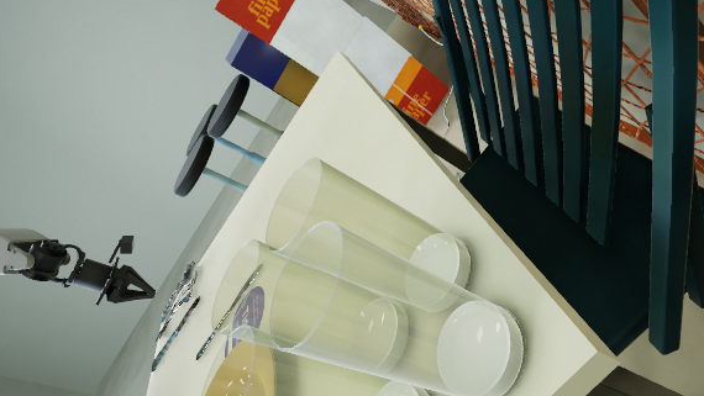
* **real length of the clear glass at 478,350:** 158 mm
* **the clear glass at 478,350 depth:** 256 mm
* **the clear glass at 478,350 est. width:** 64 mm
